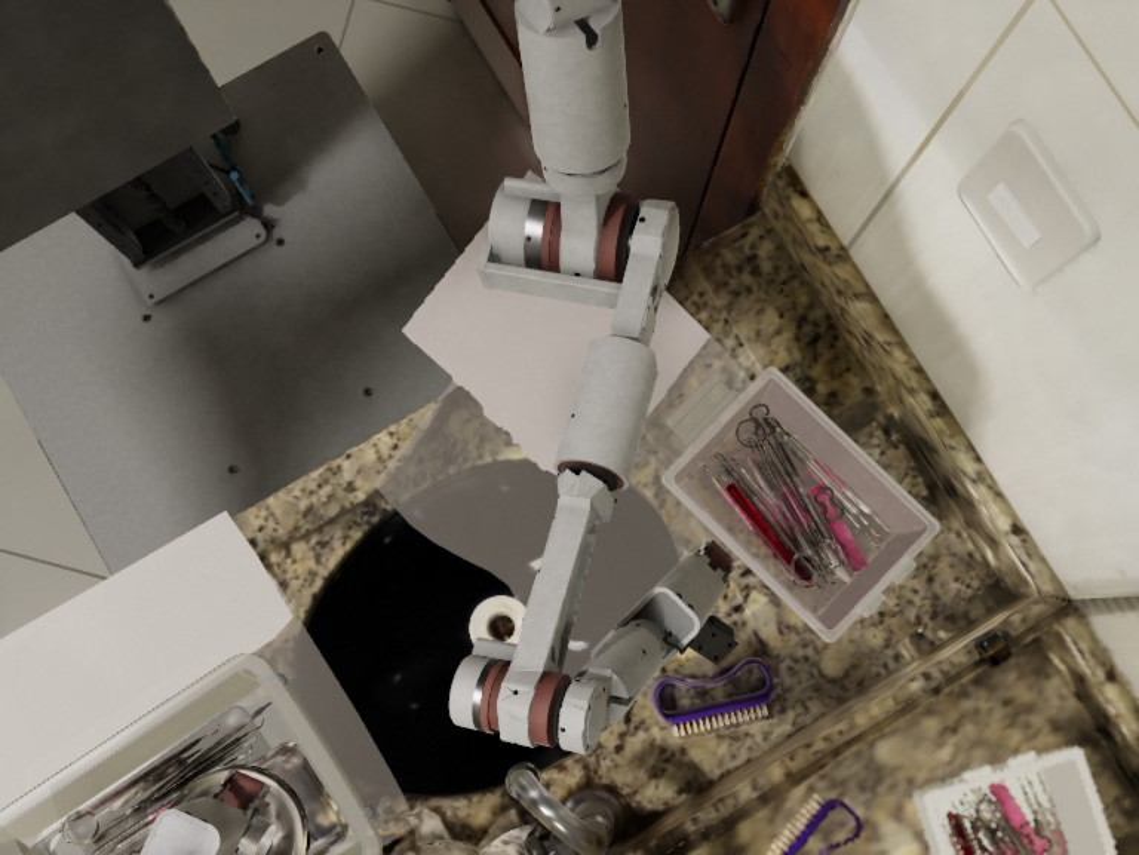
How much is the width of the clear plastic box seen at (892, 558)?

It's about 13.4 cm across.

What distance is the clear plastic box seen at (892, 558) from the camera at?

It's about 112.3 cm away.

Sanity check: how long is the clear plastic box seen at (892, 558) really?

It comes to about 22.0 cm.

